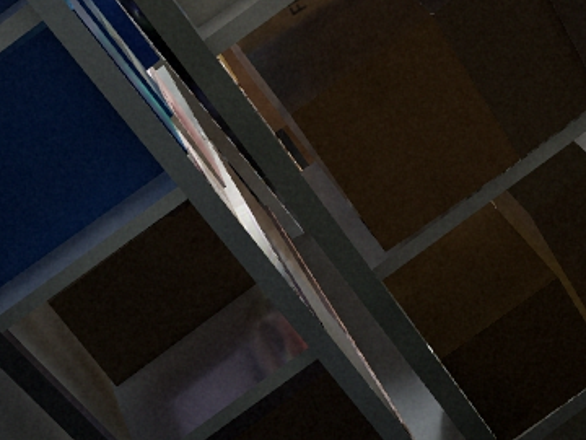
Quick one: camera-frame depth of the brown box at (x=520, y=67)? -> 2.08 m
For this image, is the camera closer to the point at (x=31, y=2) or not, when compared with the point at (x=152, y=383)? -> yes
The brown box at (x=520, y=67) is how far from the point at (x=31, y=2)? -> 0.66 m
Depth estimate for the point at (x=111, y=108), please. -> 1.96 m
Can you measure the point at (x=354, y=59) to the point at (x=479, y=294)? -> 0.51 m
